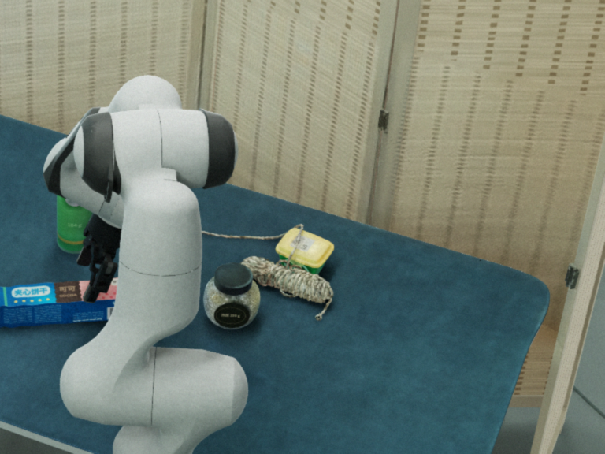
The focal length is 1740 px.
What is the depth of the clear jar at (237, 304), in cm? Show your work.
Real size ≈ 9.5 cm
Edge pixels: (203, 301), (259, 306)
Size in pixels = √((259 - 203)² + (306 - 301)²) = 56 px
Depth = focal length · real size / size in pixels = 1740 · 9.5 / 56 = 295.2 cm
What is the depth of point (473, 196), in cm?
338.6
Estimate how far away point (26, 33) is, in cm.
341.6
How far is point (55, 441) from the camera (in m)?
2.774
